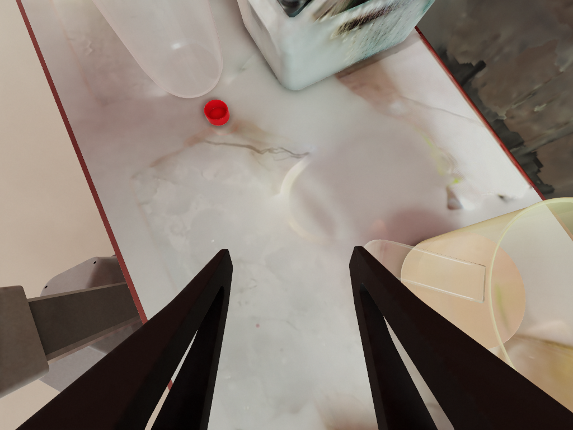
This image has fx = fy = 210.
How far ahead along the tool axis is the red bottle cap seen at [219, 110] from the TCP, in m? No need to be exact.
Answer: 0.25 m
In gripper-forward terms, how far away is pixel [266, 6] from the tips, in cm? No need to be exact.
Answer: 24 cm
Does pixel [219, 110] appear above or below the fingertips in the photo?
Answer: Above
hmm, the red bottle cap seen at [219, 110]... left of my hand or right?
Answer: Left
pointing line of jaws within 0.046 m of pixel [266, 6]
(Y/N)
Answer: N
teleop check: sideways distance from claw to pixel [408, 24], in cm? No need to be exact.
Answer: Right 16 cm
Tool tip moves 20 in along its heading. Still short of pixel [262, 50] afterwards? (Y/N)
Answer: N
